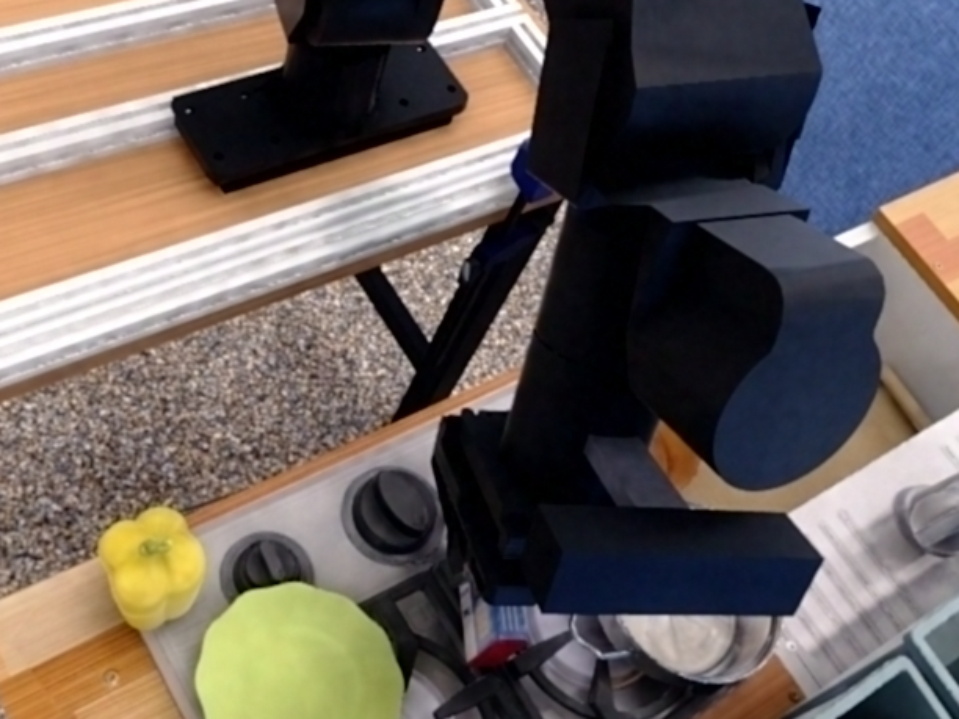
grip width for the stove knob at x=390, y=500 ... 1.9 in.
required jaw opening for the yellow pepper at x=173, y=572 ... 1.7 in.
depth of the yellow green plate at x=323, y=688 ... 18.1 in.
front-most of the yellow pepper at x=173, y=572, the stove knob at x=390, y=500 ... The yellow pepper.
